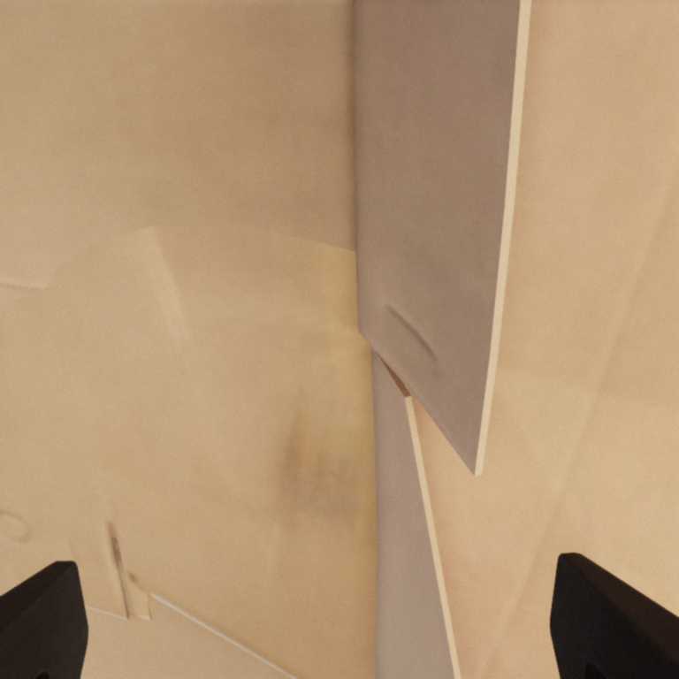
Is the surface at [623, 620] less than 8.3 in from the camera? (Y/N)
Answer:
Y
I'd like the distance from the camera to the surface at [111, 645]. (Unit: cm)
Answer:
36.6
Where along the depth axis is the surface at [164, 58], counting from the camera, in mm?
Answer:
177
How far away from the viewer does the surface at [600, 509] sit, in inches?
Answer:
8.7
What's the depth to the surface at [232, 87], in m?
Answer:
0.177
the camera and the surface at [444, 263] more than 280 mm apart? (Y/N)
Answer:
N
